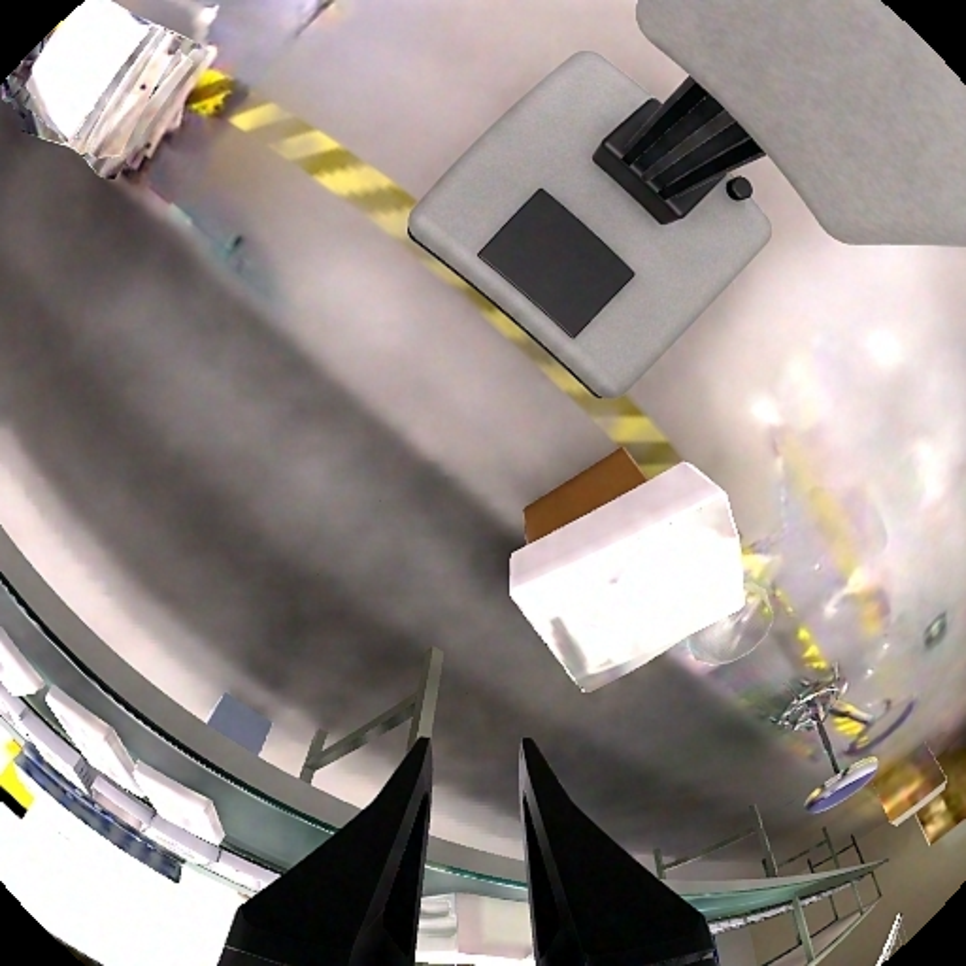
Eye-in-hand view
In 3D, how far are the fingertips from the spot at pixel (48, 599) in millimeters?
~433 millimetres.
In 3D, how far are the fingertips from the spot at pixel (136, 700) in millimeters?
~371 millimetres.
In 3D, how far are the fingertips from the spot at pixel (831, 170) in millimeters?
~261 millimetres.
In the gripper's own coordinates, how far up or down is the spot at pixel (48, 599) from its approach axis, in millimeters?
Down by 70 millimetres.
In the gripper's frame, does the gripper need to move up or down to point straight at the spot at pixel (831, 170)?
Up.
